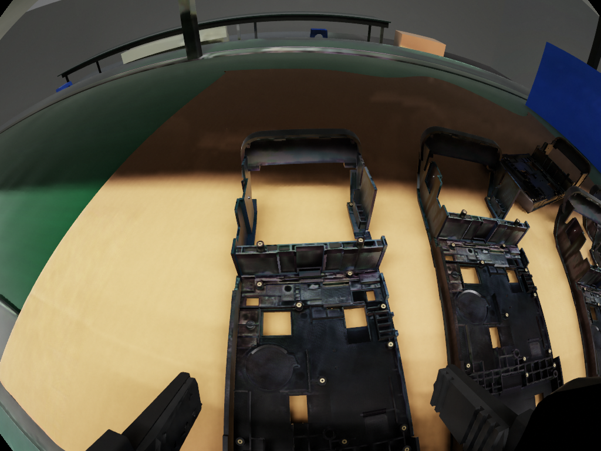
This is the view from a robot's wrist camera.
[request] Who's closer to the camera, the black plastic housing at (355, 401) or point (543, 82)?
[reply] black plastic housing at (355, 401)
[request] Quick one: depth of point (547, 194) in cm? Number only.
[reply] 18.5
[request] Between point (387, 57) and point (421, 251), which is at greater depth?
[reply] point (387, 57)
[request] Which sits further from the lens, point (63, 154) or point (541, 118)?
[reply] point (541, 118)
